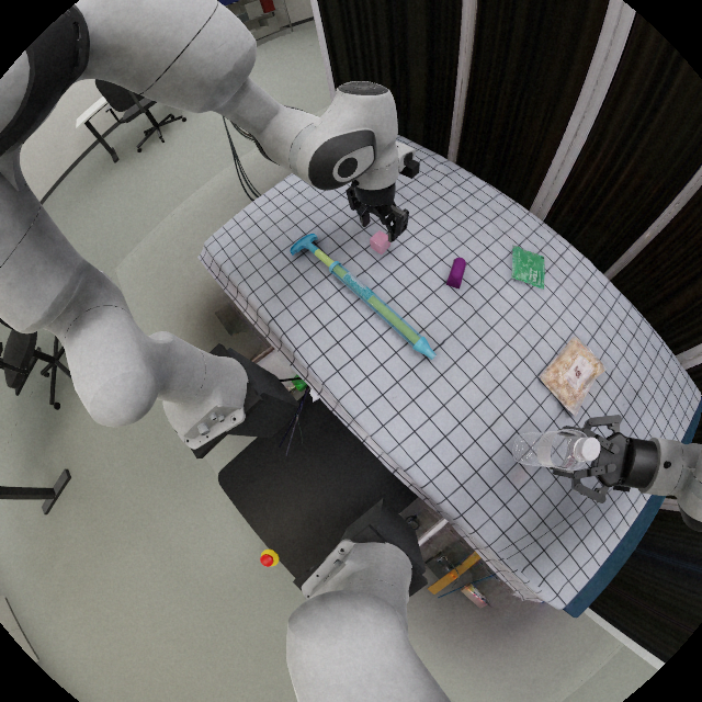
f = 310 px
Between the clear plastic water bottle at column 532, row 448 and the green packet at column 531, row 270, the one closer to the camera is the clear plastic water bottle.
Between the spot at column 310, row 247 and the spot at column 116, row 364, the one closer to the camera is the spot at column 116, row 364.
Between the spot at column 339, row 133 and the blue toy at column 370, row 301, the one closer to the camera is the spot at column 339, row 133.
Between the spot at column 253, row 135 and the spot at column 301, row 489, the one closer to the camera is the spot at column 253, row 135.
